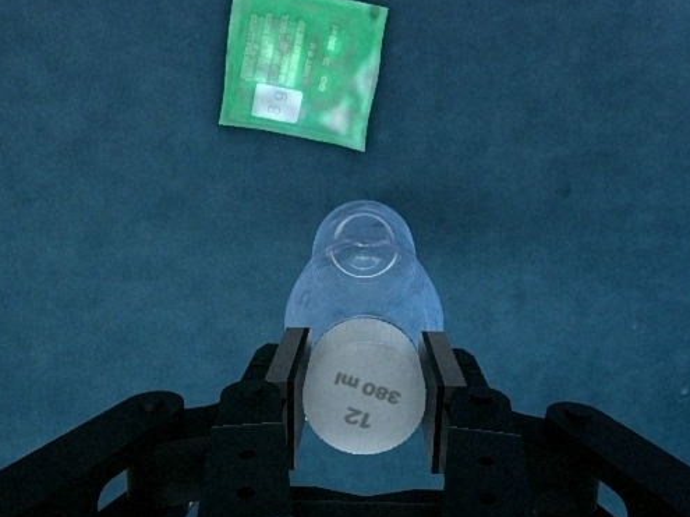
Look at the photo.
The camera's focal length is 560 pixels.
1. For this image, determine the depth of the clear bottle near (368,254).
7.1in
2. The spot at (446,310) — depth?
15.7in
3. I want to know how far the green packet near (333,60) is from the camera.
13.9in
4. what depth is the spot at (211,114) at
14.7in
